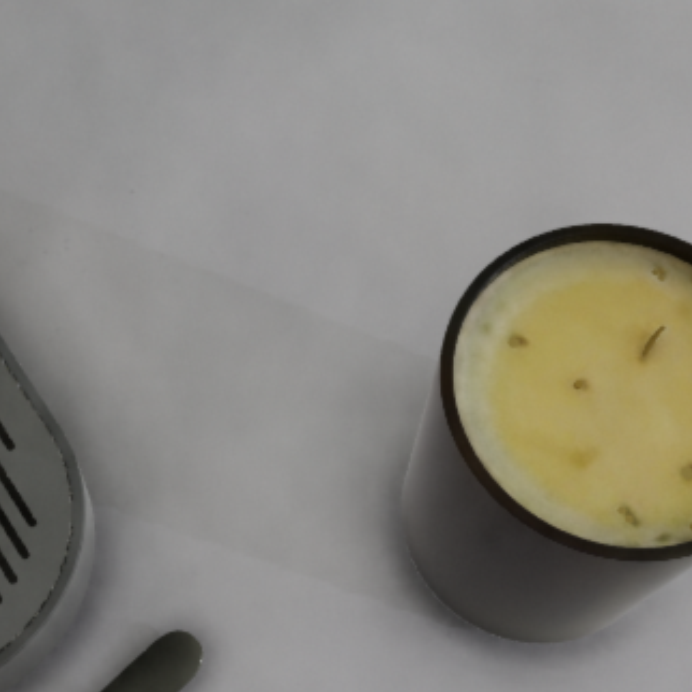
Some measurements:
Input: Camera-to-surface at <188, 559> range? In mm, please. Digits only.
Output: 362
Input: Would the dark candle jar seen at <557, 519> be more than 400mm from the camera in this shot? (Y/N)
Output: N
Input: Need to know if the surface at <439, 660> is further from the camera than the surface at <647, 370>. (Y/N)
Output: Y
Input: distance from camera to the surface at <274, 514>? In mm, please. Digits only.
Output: 371
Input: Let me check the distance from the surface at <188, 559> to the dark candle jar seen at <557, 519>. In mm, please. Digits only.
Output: 134
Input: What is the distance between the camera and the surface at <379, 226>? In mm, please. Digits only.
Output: 423
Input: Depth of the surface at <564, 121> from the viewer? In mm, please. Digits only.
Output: 449
